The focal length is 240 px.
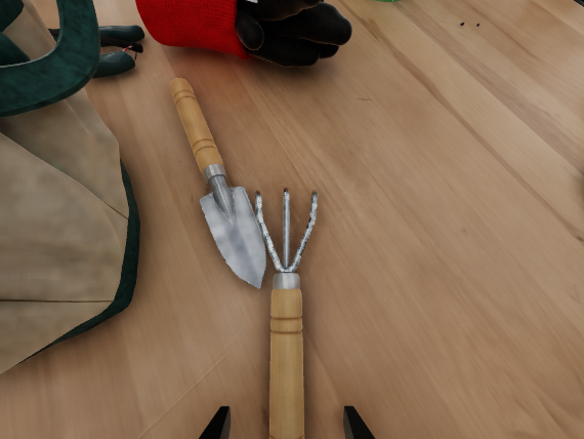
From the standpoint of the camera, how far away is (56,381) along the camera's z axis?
0.12 m

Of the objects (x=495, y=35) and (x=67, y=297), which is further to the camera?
(x=495, y=35)

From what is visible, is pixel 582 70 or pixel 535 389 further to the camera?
pixel 582 70

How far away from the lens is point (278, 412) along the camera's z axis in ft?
0.35

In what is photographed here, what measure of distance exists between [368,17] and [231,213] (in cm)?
25.0

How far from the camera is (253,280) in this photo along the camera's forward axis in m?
0.14

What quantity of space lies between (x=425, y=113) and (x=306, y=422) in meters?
0.23

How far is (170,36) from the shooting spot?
0.20 meters

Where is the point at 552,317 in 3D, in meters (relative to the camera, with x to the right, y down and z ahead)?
(0.155, 0.059, 0.143)

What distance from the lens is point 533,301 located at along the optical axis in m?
0.15

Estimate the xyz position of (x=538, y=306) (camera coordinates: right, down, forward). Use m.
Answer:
(0.149, 0.053, 0.146)

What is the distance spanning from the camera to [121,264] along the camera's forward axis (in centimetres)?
13.4

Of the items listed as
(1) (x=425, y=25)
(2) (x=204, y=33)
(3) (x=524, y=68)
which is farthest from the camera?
(1) (x=425, y=25)

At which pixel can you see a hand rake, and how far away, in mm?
(284, 376), 111 mm

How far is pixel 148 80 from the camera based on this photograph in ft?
0.68

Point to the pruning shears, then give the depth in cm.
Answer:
[123, 58], 19.9 cm

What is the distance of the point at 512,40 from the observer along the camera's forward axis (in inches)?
9.35

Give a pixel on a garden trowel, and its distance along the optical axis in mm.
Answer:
(222,208), 157 mm

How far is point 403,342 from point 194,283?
128 millimetres

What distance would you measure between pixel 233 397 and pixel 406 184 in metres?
0.17
